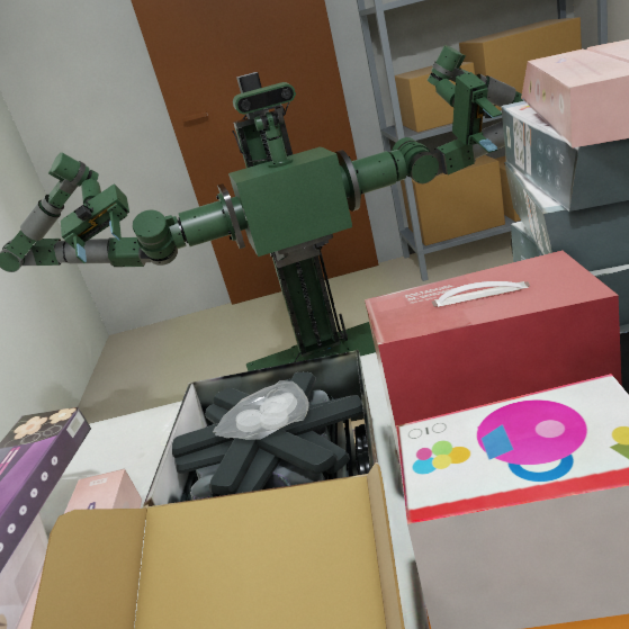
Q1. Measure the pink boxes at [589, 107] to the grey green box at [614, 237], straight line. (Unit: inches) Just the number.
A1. 6.8

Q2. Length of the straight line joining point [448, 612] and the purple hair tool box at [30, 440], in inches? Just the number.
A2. 24.3

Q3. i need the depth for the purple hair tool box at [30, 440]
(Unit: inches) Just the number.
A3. 32.9

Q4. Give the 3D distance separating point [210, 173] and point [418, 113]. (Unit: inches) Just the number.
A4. 41.8

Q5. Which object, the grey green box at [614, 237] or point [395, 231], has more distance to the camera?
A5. point [395, 231]

